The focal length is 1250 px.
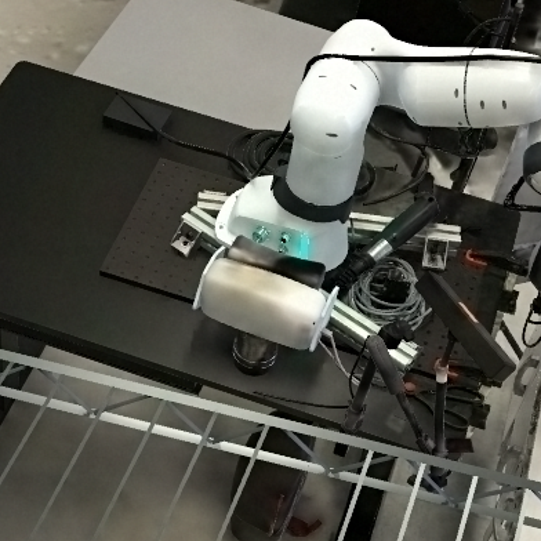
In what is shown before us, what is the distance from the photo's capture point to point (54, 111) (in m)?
2.327

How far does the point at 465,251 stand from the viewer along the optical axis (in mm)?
2199

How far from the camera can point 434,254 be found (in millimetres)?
2172

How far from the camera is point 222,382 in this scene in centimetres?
194.5

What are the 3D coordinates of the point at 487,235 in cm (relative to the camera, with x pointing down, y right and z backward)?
(-6.3, 38.9, -225.1)

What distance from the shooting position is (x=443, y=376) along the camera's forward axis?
63.57 inches

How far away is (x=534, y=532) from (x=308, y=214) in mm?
686

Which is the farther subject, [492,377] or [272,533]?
[272,533]

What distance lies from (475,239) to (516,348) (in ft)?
2.345

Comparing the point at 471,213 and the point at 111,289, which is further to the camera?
the point at 471,213

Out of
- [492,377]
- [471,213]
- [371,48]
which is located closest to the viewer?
[492,377]

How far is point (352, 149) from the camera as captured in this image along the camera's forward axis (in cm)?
184.1

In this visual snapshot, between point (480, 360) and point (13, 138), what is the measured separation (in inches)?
42.61

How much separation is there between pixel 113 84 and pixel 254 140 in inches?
14.11

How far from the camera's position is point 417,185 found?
231.6 cm

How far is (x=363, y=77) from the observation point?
70.55 inches

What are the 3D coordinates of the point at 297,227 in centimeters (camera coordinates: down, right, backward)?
(-6.9, 4.2, -198.4)
